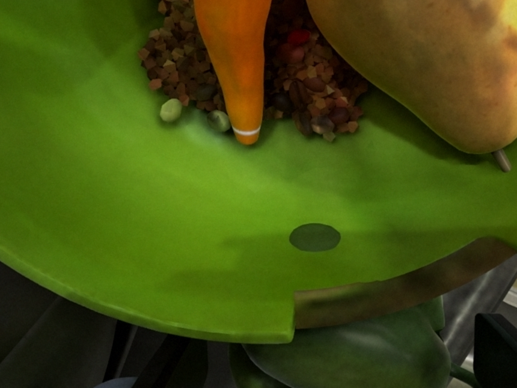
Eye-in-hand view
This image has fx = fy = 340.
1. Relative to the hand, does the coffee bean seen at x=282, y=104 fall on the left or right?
I'm going with left.
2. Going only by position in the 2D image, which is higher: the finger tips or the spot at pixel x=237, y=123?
The spot at pixel x=237, y=123 is higher in the 2D image.
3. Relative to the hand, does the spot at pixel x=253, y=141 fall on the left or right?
I'm going with left.
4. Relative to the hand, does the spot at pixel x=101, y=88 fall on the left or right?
I'm going with left.
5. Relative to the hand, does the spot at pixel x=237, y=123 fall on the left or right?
I'm going with left.
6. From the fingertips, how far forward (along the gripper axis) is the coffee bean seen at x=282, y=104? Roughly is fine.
About 1 in.
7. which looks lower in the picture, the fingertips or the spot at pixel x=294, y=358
In the picture, the spot at pixel x=294, y=358 appears lower than the fingertips.
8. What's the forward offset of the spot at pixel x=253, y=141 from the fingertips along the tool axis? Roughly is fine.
1 in forward.
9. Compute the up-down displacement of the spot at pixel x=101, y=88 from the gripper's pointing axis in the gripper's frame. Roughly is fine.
Estimate: 3 in up.
